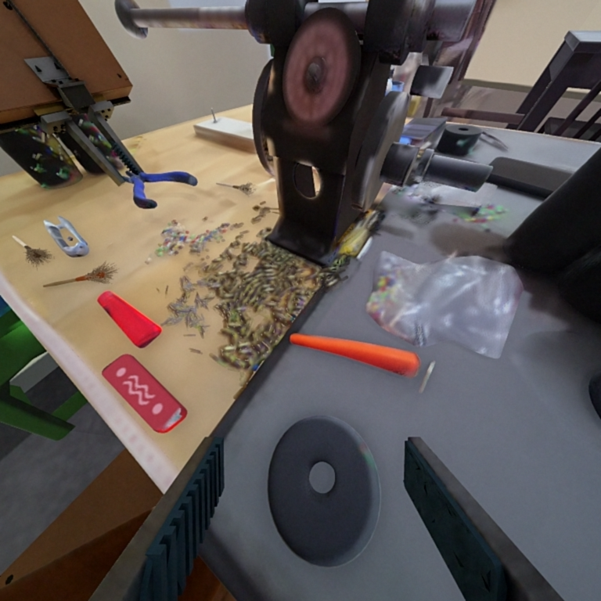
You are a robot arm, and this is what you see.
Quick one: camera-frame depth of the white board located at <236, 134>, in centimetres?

41 cm

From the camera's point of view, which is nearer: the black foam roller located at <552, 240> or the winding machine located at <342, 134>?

The winding machine

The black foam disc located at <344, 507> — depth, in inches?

4 in

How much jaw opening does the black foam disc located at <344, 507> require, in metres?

0.06 m

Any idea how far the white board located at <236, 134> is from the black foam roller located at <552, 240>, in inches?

21 in

